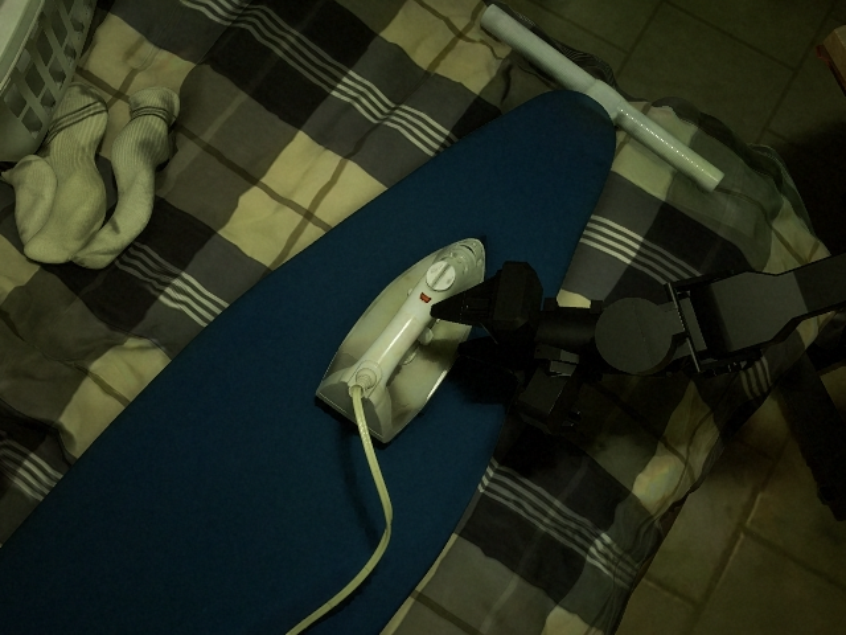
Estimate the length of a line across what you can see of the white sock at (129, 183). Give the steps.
Actual size ≈ 22.4 cm
Endpoints: (99, 268), (164, 87)
Apparent size = √((164 − 99)² + (268 − 87)²) = 192 px
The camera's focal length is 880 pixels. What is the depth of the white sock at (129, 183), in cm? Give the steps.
Distance = focal length × actual size / apparent size = 880 × 22.4 / 192 = 102.7 cm
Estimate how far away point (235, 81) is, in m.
1.024
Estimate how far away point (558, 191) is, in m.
0.998
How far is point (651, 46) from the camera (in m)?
1.837
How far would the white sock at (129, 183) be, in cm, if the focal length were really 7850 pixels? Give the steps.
Distance = focal length × actual size / apparent size = 7850 × 22.4 / 192 = 915.8 cm
